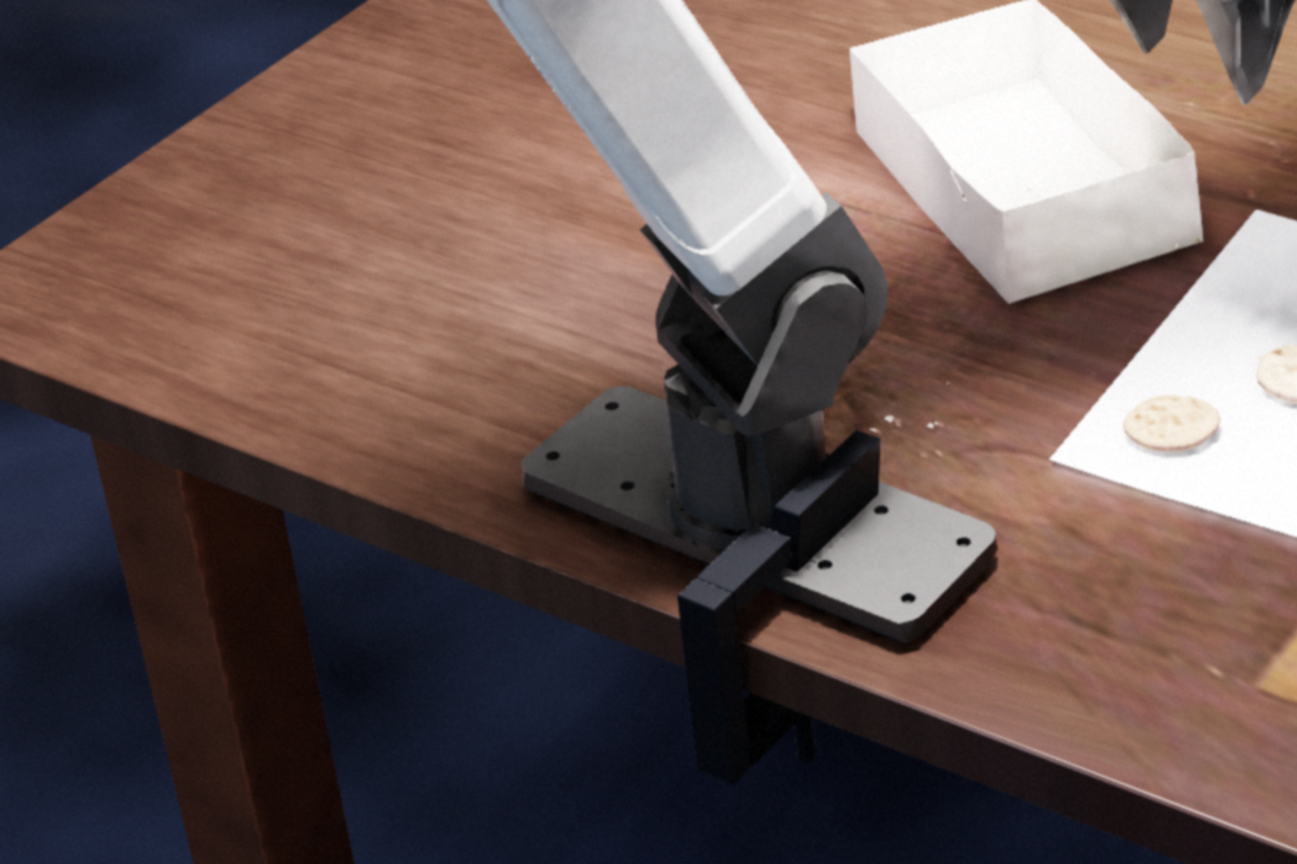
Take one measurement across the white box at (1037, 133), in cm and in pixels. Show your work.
Physical size ≈ 11.7 cm
Edges: (937, 225), (1110, 68)
Size in pixels = √((1110 − 937)² + (225 − 68)²) = 234 px
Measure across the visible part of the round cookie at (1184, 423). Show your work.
Physical size ≈ 4.1 cm
Edges: (1123, 423), (1220, 423)
Size in pixels = 1220 − 1123 = 97 px
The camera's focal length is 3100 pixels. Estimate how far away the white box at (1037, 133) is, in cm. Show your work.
Distance = focal length × physical size ÷ size in pixels = 3100 × 11.7 ÷ 234 = 155.0 cm
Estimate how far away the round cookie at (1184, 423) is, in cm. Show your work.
Distance = focal length × physical size ÷ size in pixels = 3100 × 4.1 ÷ 97 = 131.0 cm
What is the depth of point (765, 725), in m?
1.250
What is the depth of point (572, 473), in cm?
129.3
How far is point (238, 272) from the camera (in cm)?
146.0
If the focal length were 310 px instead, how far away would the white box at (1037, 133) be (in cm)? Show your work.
Distance = focal length × physical size ÷ size in pixels = 310 × 11.7 ÷ 234 = 15.5 cm
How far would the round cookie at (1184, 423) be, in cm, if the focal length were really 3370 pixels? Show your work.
Distance = focal length × physical size ÷ size in pixels = 3370 × 4.1 ÷ 97 = 142.4 cm
